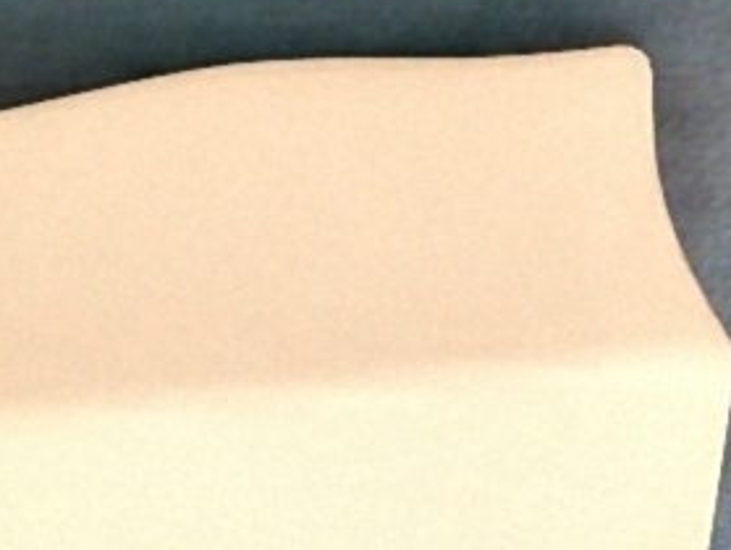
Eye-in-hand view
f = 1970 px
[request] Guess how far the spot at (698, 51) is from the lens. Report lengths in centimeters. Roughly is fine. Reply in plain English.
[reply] The camera depth at the spot at (698, 51) is 21 centimeters.
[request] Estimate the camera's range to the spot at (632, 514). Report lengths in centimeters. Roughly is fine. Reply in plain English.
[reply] The distance between the lens and the spot at (632, 514) is 21 centimeters.
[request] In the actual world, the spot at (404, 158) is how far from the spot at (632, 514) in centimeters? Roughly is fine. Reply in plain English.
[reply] The real-world distance between the spot at (404, 158) and the spot at (632, 514) is approximately 5 centimeters.
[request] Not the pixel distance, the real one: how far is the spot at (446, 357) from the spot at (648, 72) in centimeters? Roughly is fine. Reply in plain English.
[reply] The real-world distance between the spot at (446, 357) and the spot at (648, 72) is approximately 4 centimeters.
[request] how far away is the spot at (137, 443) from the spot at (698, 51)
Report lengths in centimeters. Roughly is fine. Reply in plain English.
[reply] The direct distance between the spot at (698, 51) and the spot at (137, 443) works out to 8 centimeters.
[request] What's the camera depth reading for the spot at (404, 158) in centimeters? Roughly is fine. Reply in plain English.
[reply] The distance from the camera to the spot at (404, 158) is 20 centimeters.
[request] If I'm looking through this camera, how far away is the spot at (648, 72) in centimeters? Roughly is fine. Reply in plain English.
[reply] Along the camera's viewing axis, the spot at (648, 72) is 21 centimeters out.
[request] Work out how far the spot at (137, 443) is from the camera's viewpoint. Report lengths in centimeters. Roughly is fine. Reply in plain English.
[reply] The estimated depth of the spot at (137, 443) from the camera is 19 centimeters.
